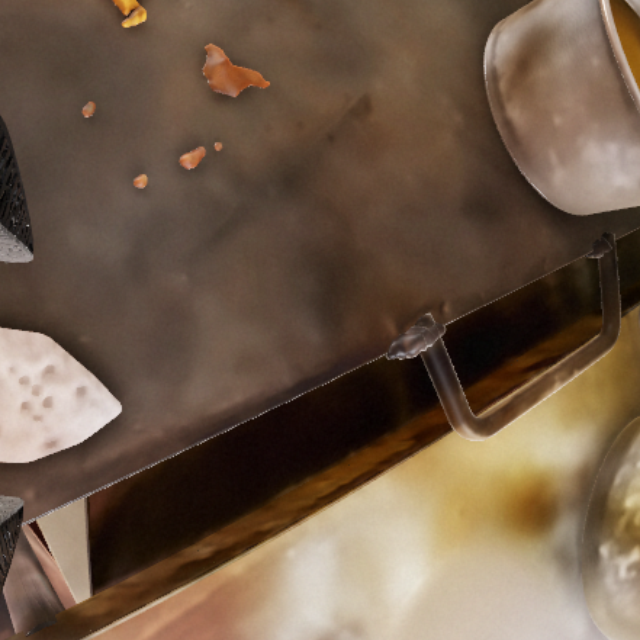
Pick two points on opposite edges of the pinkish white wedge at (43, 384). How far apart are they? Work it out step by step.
Real span ≈ 4.4 cm
Edge pixels: (24, 462), (55, 341)
Apparent span = √((55 - 24)² + (462 - 341)²) = 125 px
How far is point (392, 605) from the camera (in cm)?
32.3
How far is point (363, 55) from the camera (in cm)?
29.0
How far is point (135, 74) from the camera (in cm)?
24.1
